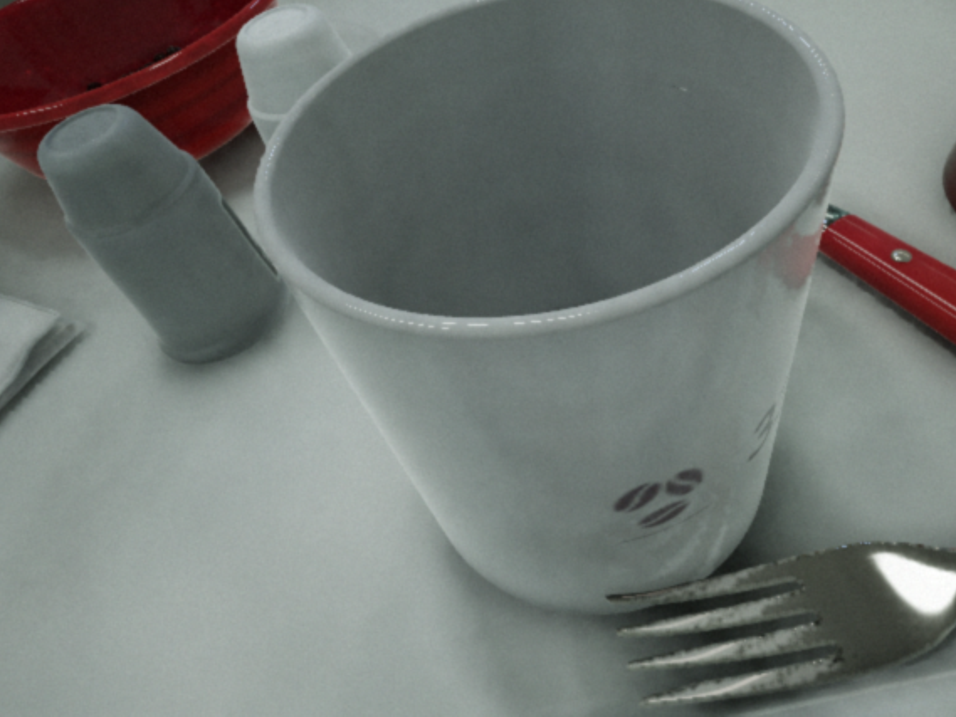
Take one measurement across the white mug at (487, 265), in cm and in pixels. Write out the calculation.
True size ≈ 7.3 cm
Edges: (253, 212), (797, 336)
Size in the image = √((797 − 253)² + (336 − 212)²) = 558 px
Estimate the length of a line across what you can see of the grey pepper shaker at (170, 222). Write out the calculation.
True size ≈ 3.8 cm
Edges: (105, 273), (216, 187)
Size in the image = √((216 − 105)² + (273 − 187)²) = 140 px
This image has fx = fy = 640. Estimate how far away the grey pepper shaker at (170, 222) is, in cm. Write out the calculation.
Depth = focal length × true size ÷ size in the image = 640 × 3.8 ÷ 140 = 17.4 cm
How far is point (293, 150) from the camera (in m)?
0.10
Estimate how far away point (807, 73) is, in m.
0.09
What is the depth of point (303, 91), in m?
0.18
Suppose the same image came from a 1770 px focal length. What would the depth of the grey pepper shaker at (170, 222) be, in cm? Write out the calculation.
Depth = focal length × true size ÷ size in the image = 1770 × 3.8 ÷ 140 = 48.0 cm
